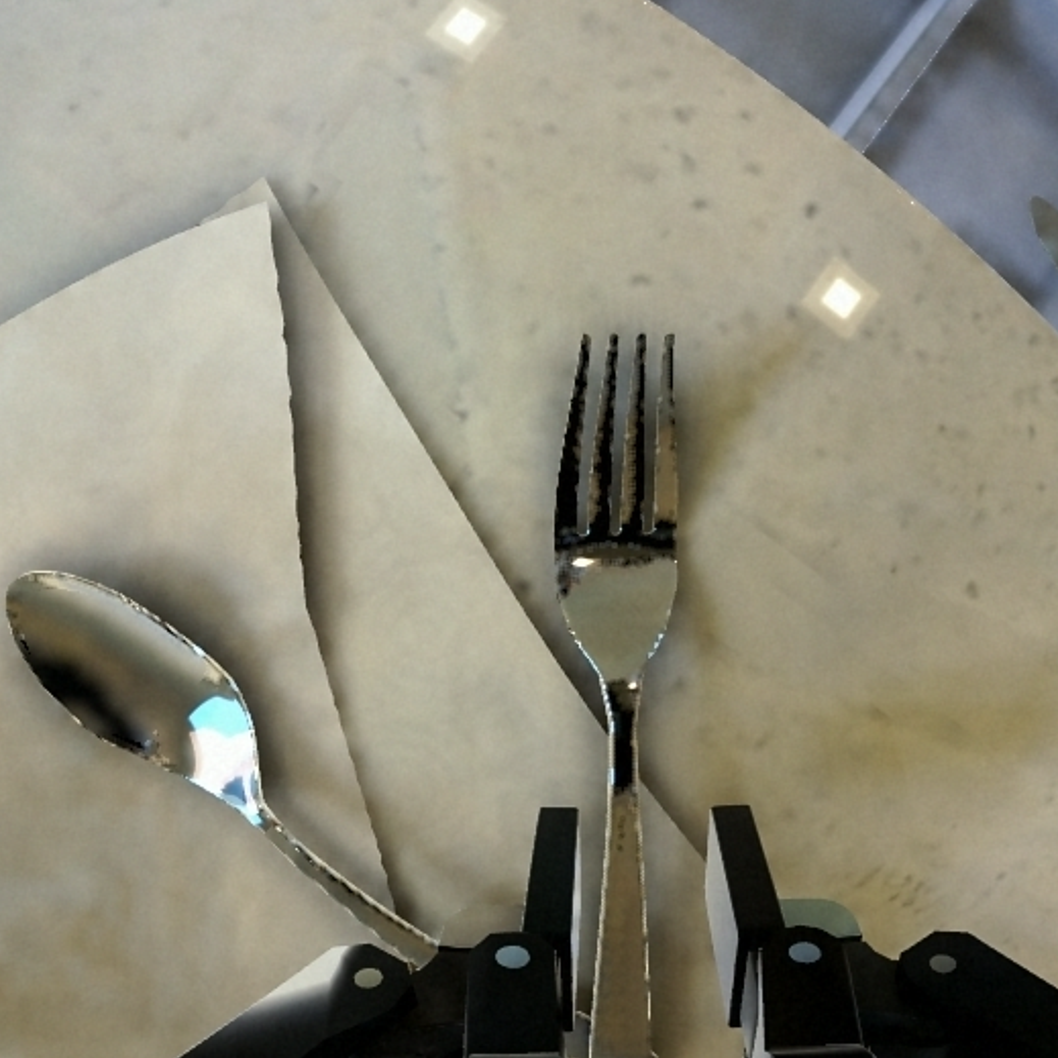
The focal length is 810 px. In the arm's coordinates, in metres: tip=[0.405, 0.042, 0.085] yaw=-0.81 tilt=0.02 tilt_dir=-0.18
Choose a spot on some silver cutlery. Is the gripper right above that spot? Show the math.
Silver cutlery: at (131, 669)
Spot straight below the gripper: (637, 791)
Gap right in the picture: about -0.116 m
Gap up in the picture: about 0.022 m
Picture right, in the arm's axes = (cos(yaw), sin(yaw)) = (cos(-0.81), sin(-0.81)) = (0.689, -0.724)
Picture up, in the arm's axes = (-sin(yaw), cos(yaw)) = (0.724, 0.689)
Move = gap right * picture right + gap up * picture up = -0.116 * (0.689, -0.724) + 0.022 * (0.724, 0.689) = (-0.064, 0.099) m
Target = tip + move = (0.405, 0.042) + (-0.064, 0.099) = (0.341, 0.141) m
Length of the move = sqrt((-0.064)^2 + 0.099^2) = 0.118 m
Lined up (within 0.02 m)? 0.118 >= 0.02, so no
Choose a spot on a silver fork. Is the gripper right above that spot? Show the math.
Silver fork: at (616, 602)
Spot straight below the gripper: (637, 791)
Gap right in the picture: about -0.004 m
Gap up in the picture: about 0.039 m
Picture right, in the arm's axes = (cos(yaw), sin(yaw)) = (cos(-0.81), sin(-0.81)) = (0.689, -0.724)
Picture up, in the arm's axes = (-sin(yaw), cos(yaw)) = (0.724, 0.689)
Move = gap right * picture right + gap up * picture up = -0.004 * (0.689, -0.724) + 0.039 * (0.724, 0.689) = (0.025, 0.030) m
Target = tip + move = (0.405, 0.042) + (0.025, 0.030) = (0.430, 0.072) m
Length of the move = sqrt(0.025^2 + 0.030^2) = 0.039 m
Lined up (within 0.02 m)? 0.039 >= 0.02, so no
